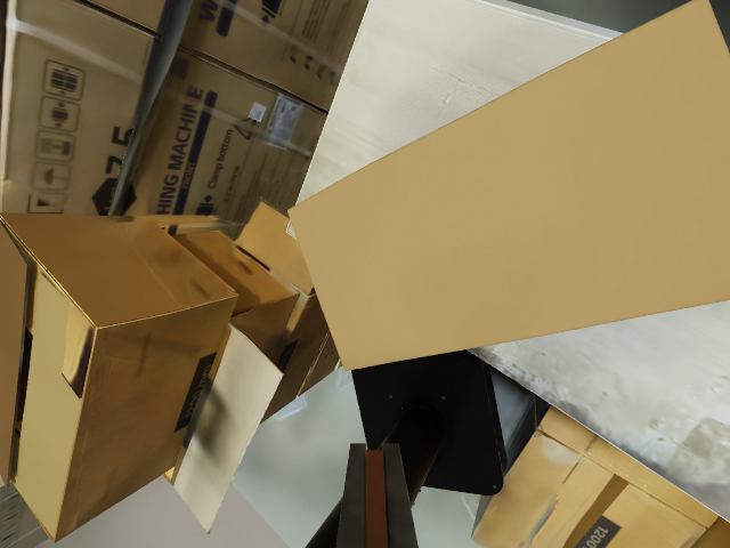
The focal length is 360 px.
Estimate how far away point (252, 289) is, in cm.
86.8
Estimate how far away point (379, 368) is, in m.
1.295
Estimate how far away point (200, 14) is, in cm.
79.1
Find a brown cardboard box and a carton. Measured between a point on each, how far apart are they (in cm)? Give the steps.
Brown cardboard box: pixel (521, 228), depth: about 43.8 cm
Carton: pixel (327, 355), depth: about 137.7 cm
Difference across the image: about 49.7 cm
Depth difference = 137.7 - 43.8 = 93.9 cm
Total distance = sqrt(difference across the image^2 + depth difference^2) = sqrt(49.7^2 + 93.9^2) = 106.2 cm
